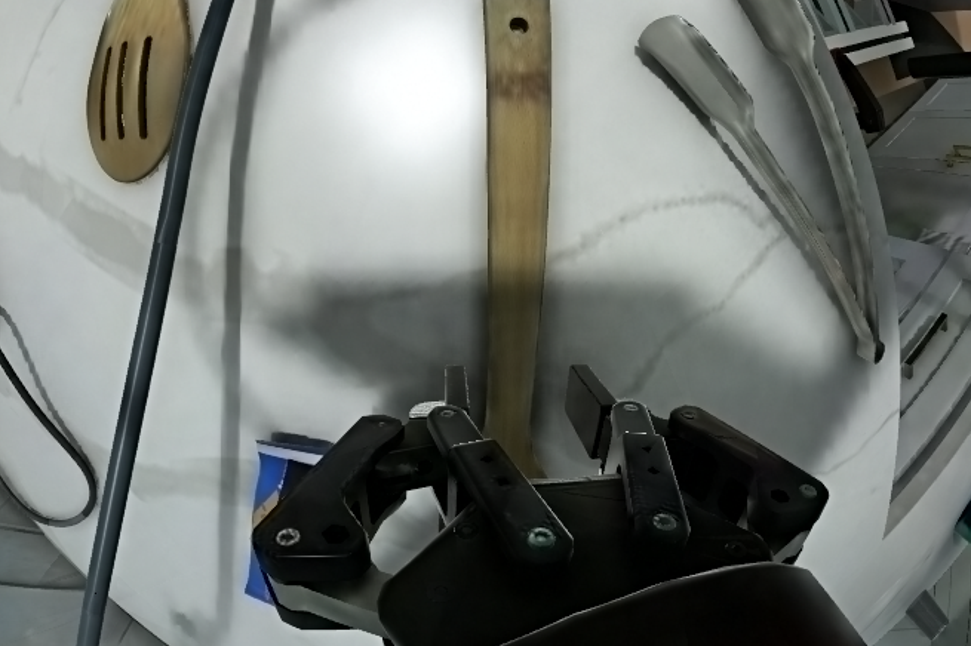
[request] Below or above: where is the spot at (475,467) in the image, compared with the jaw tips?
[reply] below
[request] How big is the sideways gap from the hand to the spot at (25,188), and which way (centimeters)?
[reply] 25.3 cm to the left
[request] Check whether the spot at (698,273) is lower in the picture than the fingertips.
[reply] no
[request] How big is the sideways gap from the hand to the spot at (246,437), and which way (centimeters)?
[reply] 12.3 cm to the left
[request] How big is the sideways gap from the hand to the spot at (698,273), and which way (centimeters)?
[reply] 8.4 cm to the right
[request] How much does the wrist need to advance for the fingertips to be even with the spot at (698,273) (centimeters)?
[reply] ~1.0 cm
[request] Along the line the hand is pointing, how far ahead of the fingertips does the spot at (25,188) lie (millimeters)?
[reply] ~9 mm
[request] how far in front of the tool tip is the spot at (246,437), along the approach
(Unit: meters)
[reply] ~0.009 m
